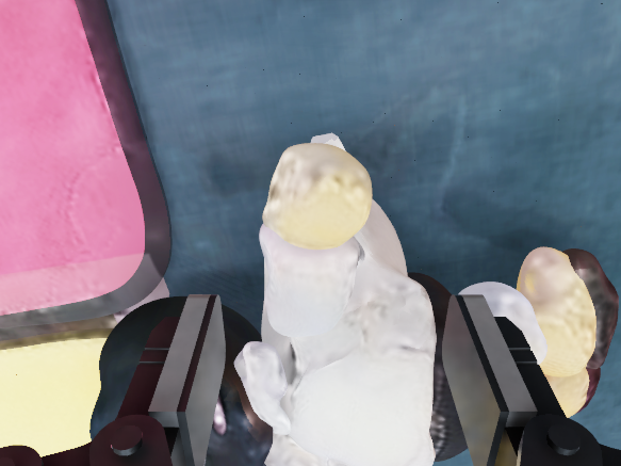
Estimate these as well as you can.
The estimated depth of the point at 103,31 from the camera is 166 millimeters.
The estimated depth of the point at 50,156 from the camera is 186 millimeters.
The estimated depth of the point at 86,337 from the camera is 226 millimeters.
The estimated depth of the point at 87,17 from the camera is 164 millimeters.
